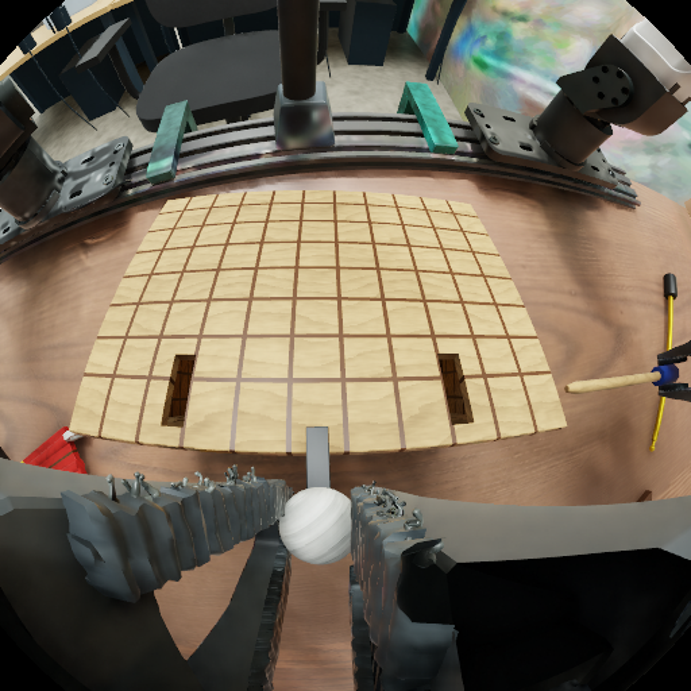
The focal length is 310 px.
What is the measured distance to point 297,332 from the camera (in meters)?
0.10

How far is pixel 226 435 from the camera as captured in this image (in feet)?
0.26

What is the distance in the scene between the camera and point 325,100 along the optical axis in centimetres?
17.5

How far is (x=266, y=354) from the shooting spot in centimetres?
9.5

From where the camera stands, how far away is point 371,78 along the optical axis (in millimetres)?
1167

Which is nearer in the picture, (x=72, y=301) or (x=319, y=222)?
(x=319, y=222)

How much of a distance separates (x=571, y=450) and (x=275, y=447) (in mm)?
263

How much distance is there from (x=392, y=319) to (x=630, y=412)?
32.2 centimetres

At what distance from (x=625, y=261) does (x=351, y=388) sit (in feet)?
1.27

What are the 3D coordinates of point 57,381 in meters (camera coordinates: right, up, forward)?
(-0.245, -0.030, 0.177)

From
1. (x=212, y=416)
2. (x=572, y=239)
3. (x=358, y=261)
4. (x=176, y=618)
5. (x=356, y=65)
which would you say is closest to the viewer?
(x=212, y=416)

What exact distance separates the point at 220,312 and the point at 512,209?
266 millimetres

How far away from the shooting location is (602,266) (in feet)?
0.79

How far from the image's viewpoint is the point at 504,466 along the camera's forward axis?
202mm

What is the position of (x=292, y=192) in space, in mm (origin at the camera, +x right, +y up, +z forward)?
(-28, 81, 146)

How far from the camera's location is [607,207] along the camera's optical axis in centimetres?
25.9

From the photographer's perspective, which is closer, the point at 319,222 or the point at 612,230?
the point at 319,222
